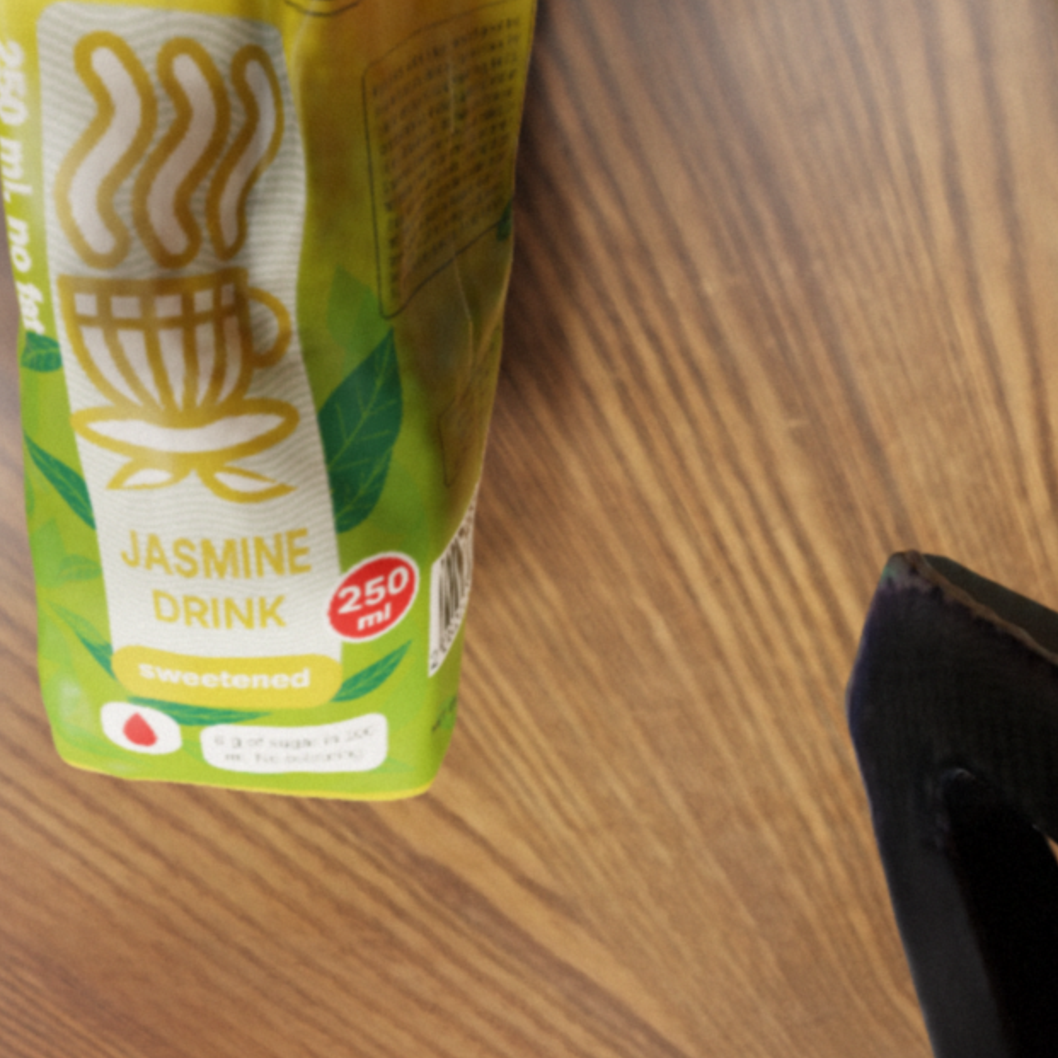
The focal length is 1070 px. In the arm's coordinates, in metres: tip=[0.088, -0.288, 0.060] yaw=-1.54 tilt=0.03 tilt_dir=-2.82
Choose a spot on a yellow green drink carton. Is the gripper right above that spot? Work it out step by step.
Yellow green drink carton: at (321, 373)
Going straight down, the gripper lands at: (373, 364)
Error right in the image ≈ -0.005 m
Error up in the image ≈ 0.000 m
Image right, in the arm's axes = (cos(yaw), sin(yaw)) = (cos(-1.54), sin(-1.54)) = (0.031, -1.000)
Image up, in the arm's axes = (-sin(yaw), cos(yaw)) = (1.000, 0.031)
Move = error right · image right + error up · image up = -0.005 · (0.031, -1.000) + 0.000 · (1.000, 0.031) = (0.000, 0.005) m
New position = tip + move = (0.088, -0.288) + (0.000, 0.005) = (0.088, -0.283) m
Distance to move = √(0.000² + 0.005²) = 0.005 m
Lined up (within 0.02 m)? 0.005 < 0.02, so yes
